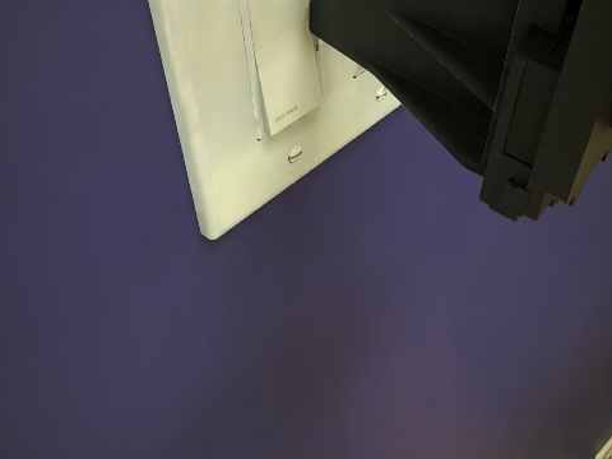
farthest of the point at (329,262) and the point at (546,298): the point at (546,298)
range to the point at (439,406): 55.0 centimetres
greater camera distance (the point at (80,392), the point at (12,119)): the point at (80,392)
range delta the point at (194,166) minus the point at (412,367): -21.7 centimetres
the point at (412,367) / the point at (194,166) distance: 25.7 centimetres
